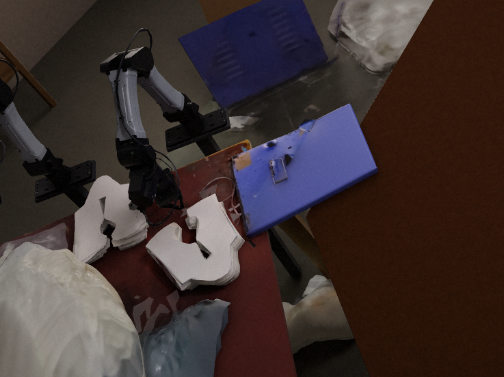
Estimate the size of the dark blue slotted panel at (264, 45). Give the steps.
True size ≈ 60.8 cm
Opposite edges: (200, 75), (313, 23)
Size in pixels = √((313 - 200)² + (75 - 23)²) = 124 px
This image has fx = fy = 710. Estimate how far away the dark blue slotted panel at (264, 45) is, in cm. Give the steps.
Depth = focal length · true size / size in pixels = 710 · 60.8 / 124 = 348.1 cm
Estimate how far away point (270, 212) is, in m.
1.890
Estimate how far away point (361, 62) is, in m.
3.564
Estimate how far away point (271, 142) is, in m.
2.042
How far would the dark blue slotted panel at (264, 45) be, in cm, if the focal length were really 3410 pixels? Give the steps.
Depth = focal length · true size / size in pixels = 3410 · 60.8 / 124 = 1672.0 cm
